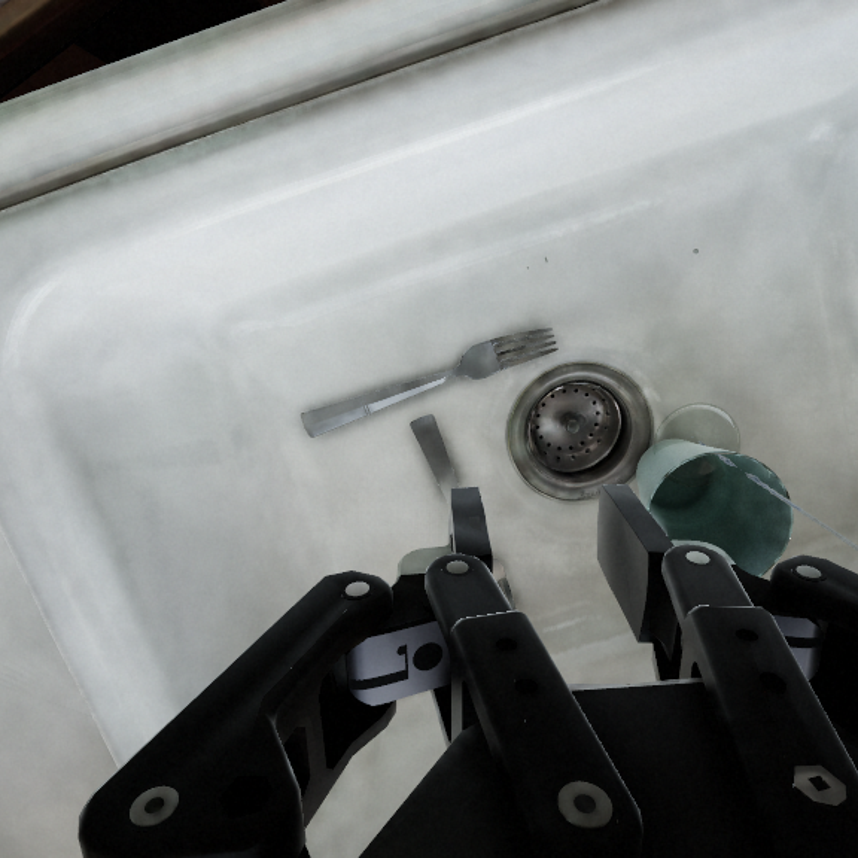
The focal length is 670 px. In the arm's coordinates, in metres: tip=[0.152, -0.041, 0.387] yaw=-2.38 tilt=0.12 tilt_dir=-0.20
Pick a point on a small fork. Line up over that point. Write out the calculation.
Small fork: at (437, 458)
Where the gripper would land: (486, 362)
Offset right in the picture ~ -0.039 m
Offset up in the picture ~ -0.074 m
Picture right, in the arm's axes = (cos(yaw), sin(yaw)) = (cos(-2.38), sin(-2.38)) = (-0.724, -0.690)
Picture up, in the arm's axes = (-sin(yaw), cos(yaw)) = (0.690, -0.724)
Move = offset right * picture right + offset up * picture up = -0.039 * (-0.724, -0.690) + (-0.074) * (0.690, -0.724) = (-0.023, 0.080) m
Target = tip + move = (0.152, -0.041) + (-0.023, 0.080) = (0.129, 0.039) m
Length of the move = sqrt((-0.023)**2 + 0.080**2) = 0.083 m
Lined up already (within 0.02 m)? 0.083 >= 0.02, so no
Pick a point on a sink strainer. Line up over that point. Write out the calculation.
Sink strainer: at (581, 411)
Where the gripper would land: (486, 362)
Offset right in the picture ~ 0.082 m
Offset up in the picture ~ -0.049 m
Picture right, in the arm's axes = (cos(yaw), sin(yaw)) = (cos(-2.38), sin(-2.38)) = (-0.724, -0.690)
Picture up, in the arm's axes = (-sin(yaw), cos(yaw)) = (0.690, -0.724)
Move = offset right * picture right + offset up * picture up = 0.082 * (-0.724, -0.690) + (-0.049) * (0.690, -0.724) = (-0.093, -0.021) m
Target = tip + move = (0.152, -0.041) + (-0.093, -0.021) = (0.059, -0.062) m
Length of the move = sqrt((-0.093)**2 + (-0.021)**2) = 0.095 m
Lined up already (within 0.02 m)? 0.095 >= 0.02, so no
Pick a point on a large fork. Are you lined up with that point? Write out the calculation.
Large fork: at (328, 419)
Where the gripper would land: (486, 362)
Offset right in the picture ~ -0.123 m
Offset up in the picture ~ -0.042 m
Picture right, in the arm's axes = (cos(yaw), sin(yaw)) = (cos(-2.38), sin(-2.38)) = (-0.724, -0.690)
Picture up, in the arm's axes = (-sin(yaw), cos(yaw)) = (0.690, -0.724)
Move = offset right * picture right + offset up * picture up = -0.123 * (-0.724, -0.690) + (-0.042) * (0.690, -0.724) = (0.060, 0.115) m
Target = tip + move = (0.152, -0.041) + (0.060, 0.115) = (0.212, 0.074) m
Length of the move = sqrt(0.060**2 + 0.115**2) = 0.130 m
Lined up (within 0.02 m)? 0.130 >= 0.02, so no
